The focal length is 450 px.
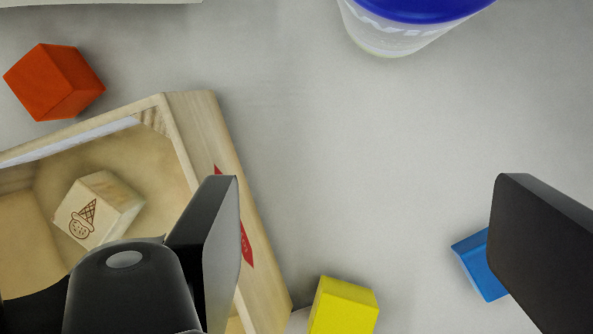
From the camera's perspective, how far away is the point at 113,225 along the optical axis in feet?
0.77

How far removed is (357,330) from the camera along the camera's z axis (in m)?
0.22

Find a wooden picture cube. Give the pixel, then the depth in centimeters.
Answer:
[84,205], 23.5 centimeters

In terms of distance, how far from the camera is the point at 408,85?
23.0 cm

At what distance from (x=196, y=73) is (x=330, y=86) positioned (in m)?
0.07

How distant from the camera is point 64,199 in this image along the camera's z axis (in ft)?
0.77

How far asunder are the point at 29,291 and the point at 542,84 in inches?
11.36

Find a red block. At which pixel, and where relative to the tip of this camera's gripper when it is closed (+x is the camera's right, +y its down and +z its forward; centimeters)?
[37, 85], offset (-14.7, -5.1, 12.8)

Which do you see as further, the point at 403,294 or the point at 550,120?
the point at 403,294

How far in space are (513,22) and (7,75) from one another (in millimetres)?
255

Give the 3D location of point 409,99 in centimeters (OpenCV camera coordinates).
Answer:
(5.8, -3.5, 23.2)

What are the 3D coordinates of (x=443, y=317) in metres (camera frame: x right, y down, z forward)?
(0.081, 0.083, 0.249)

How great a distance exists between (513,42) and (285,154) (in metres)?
0.13

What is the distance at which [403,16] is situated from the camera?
0.322 feet

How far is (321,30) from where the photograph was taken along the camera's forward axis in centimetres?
23.2

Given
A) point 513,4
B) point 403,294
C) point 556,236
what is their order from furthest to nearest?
point 403,294, point 513,4, point 556,236

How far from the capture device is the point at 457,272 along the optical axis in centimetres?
24.4

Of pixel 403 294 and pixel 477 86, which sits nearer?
pixel 477 86

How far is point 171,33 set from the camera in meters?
0.24
